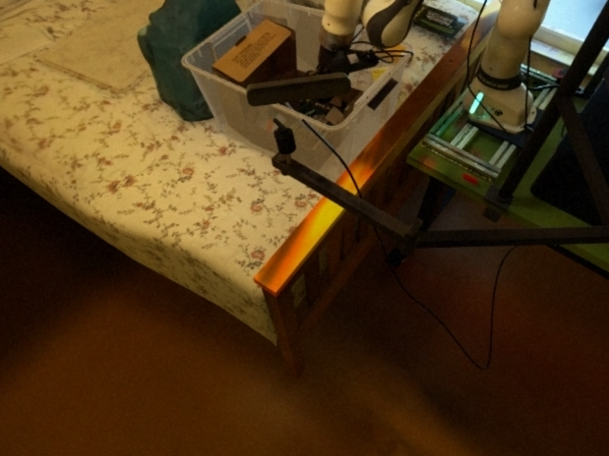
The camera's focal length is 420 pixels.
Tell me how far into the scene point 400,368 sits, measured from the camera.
Depth: 1.69m.
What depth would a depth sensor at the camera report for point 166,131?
It's roughly 1.36m from the lens.
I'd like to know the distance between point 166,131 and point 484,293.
Roughly 1.46m.
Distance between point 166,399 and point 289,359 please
I get 0.58m.
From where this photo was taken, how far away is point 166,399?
Estimated at 1.68m.
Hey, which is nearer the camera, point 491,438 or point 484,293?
Pretty sure it's point 491,438.
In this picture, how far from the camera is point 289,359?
Point 289,359 sits about 1.47m away.
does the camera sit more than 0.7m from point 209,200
yep
